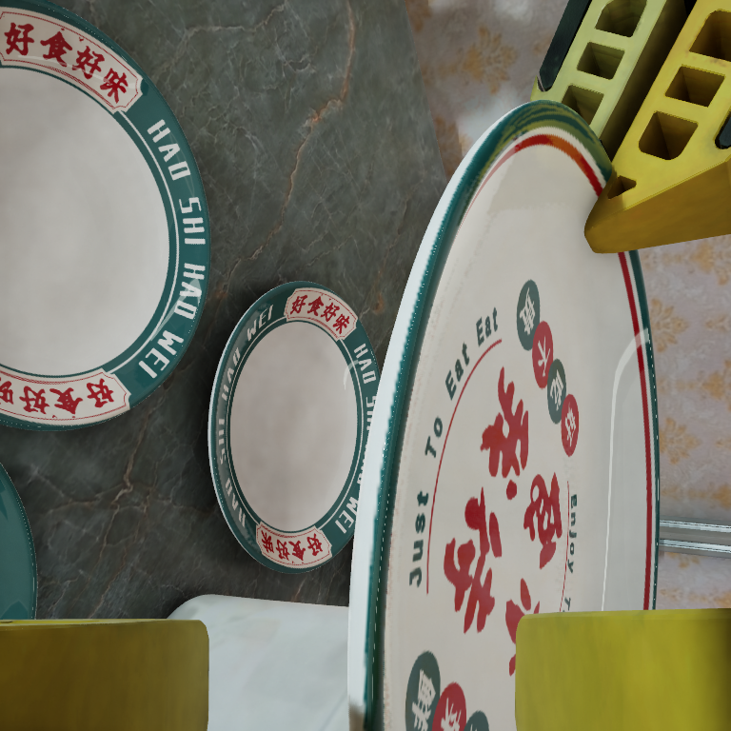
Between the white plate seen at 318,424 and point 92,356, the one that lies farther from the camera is the white plate seen at 318,424.
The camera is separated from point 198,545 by 414 mm.
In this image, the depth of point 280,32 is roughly 484 mm.
